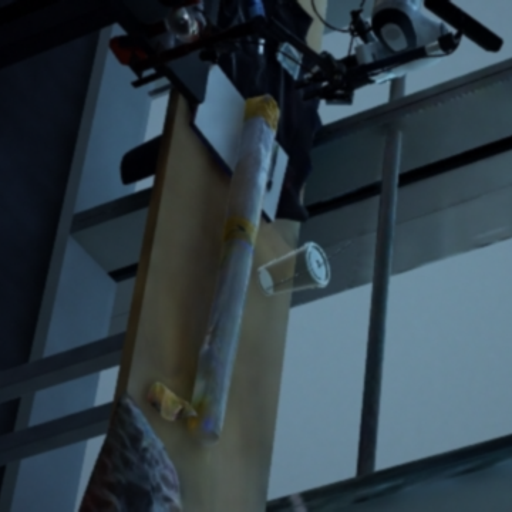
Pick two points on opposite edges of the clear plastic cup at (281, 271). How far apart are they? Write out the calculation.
Actual size ≈ 7.1 cm
Endpoints: (277, 258), (288, 292)
Size in the image = sqrt((288 - 277)^2 + (292 - 258)^2) = 36 px
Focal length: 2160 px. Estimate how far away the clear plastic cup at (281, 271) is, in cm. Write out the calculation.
Depth = focal length * actual size / size in the image = 2160 * 7.1 / 36 = 426.0 cm
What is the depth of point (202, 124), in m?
4.29
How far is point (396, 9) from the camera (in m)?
4.42
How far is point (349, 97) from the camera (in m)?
4.61
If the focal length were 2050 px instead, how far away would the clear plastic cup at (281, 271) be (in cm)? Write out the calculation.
Depth = focal length * actual size / size in the image = 2050 * 7.1 / 36 = 404.3 cm
